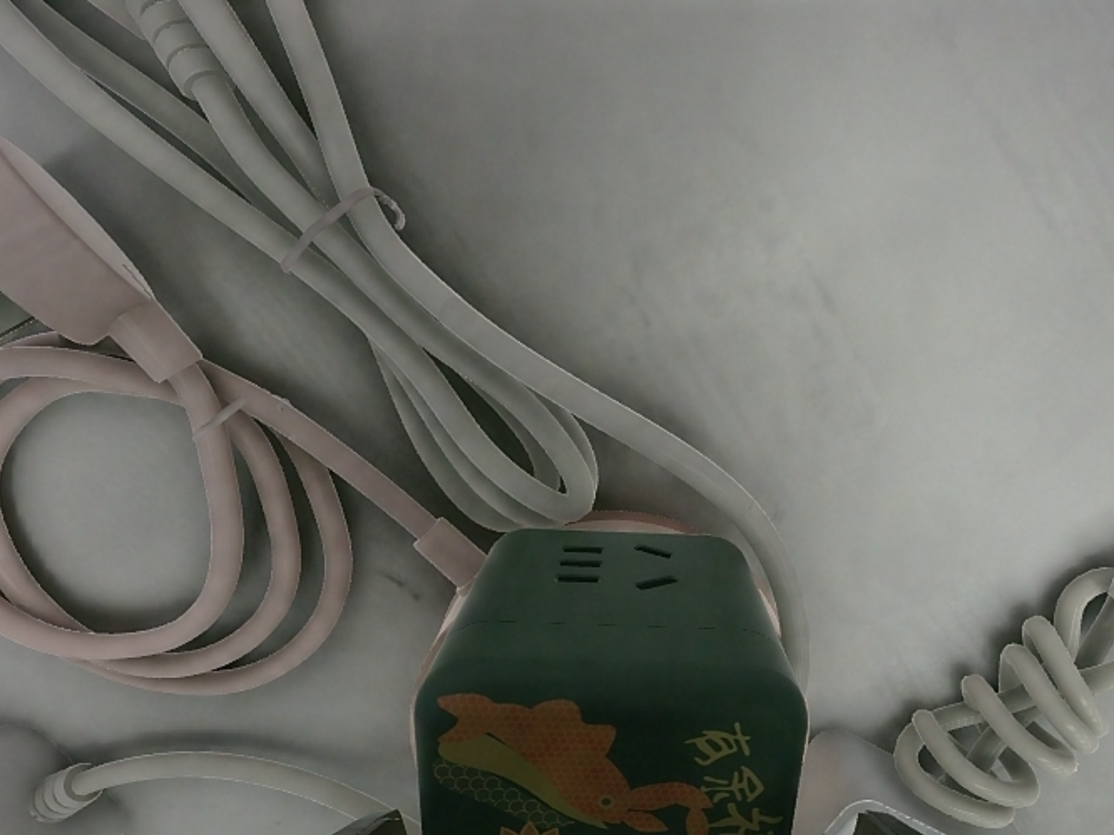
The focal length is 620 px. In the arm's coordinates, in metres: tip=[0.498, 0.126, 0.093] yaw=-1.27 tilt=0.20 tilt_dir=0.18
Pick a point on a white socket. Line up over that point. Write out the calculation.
White socket: at (27, 778)
Going straight down, the gripper lands at: (631, 661)
Offset right in the picture ≈ -0.173 m
Offset up in the picture ≈ -0.049 m
Picture right, in the arm's axes = (cos(yaw), sin(yaw)) = (cos(-1.27), sin(-1.27)) = (0.296, -0.955)
Picture up, in the arm's axes = (-sin(yaw), cos(yaw)) = (0.955, 0.296)
Move = offset right × picture right + offset up × picture up = -0.173 × (0.296, -0.955) + (-0.049) × (0.955, 0.296) = (-0.098, 0.151) m
Target = tip + move = (0.498, 0.126) + (-0.098, 0.151) = (0.400, 0.277) m
Distance to move = √((-0.098)² + 0.151²) = 0.180 m
Lined up already (within 0.02 m)? 0.180 ≥ 0.02, so no
